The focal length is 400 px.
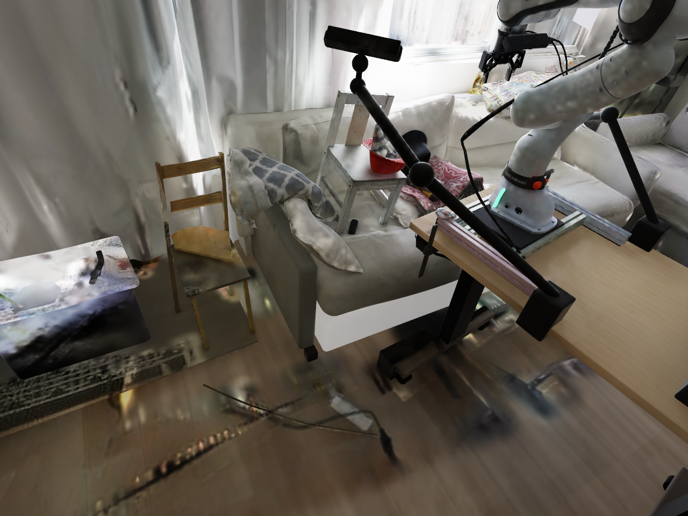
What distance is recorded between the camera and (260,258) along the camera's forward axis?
6.747ft

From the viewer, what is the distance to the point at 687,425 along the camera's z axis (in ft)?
2.813

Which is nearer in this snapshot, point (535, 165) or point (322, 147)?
point (535, 165)

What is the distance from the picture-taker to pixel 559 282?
1.159 m

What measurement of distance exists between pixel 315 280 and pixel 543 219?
0.815 metres

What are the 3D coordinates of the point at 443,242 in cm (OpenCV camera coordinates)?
(31.0, -4.8, 125.3)

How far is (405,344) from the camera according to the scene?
180.7 cm

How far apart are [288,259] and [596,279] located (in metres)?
1.038

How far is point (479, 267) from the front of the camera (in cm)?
118.1

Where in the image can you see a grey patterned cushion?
[265, 182]

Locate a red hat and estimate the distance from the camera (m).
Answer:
[386,167], 1.643 m

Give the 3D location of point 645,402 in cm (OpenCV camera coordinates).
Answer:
(67.1, 32.1, 89.7)

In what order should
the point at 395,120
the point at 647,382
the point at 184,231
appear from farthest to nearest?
the point at 395,120, the point at 184,231, the point at 647,382

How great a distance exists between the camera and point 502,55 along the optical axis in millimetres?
1317

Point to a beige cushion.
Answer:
(315, 238)

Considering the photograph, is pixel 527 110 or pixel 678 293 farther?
pixel 678 293

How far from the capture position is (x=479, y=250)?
118.8cm

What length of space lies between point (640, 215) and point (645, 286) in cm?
167.1

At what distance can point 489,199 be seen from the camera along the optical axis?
1.361 m

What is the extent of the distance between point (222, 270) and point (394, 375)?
877 mm

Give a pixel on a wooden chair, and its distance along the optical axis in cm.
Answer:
(201, 265), 172.3 cm
